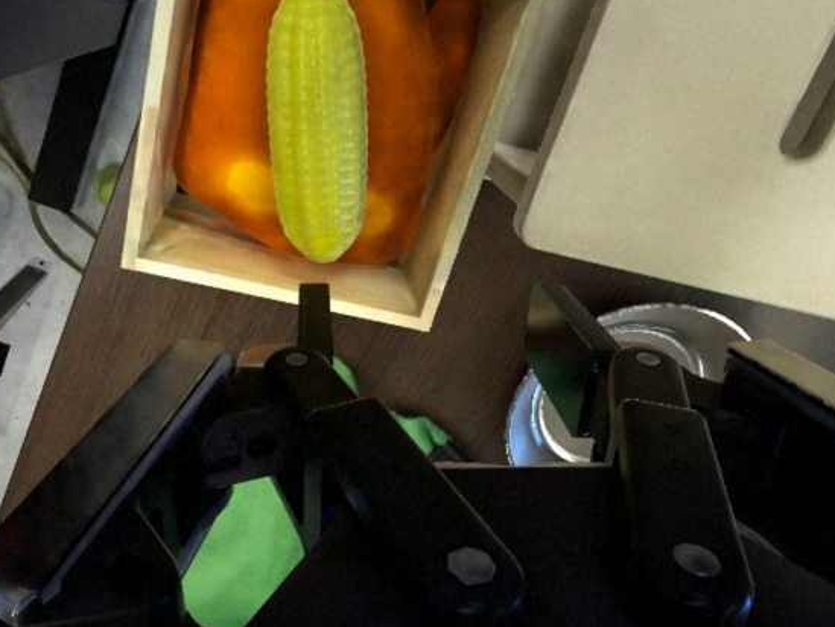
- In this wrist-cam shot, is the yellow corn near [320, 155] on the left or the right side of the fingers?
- Should be left.
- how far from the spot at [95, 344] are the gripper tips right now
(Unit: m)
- approx 0.227 m
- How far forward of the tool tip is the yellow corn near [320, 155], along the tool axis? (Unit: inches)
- The yellow corn near [320, 155] is 2.3 in ahead.
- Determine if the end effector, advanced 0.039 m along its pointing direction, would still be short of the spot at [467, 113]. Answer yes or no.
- Yes.
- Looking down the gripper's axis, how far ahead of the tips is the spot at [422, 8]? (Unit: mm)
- 100 mm from the fingertips.
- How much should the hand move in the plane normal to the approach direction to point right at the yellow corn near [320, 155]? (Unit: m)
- The gripper should go 0.027 m left and 0.027 m up.
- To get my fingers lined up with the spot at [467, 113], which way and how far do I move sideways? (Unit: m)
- Roughly 0.027 m right for the spot at [467, 113].
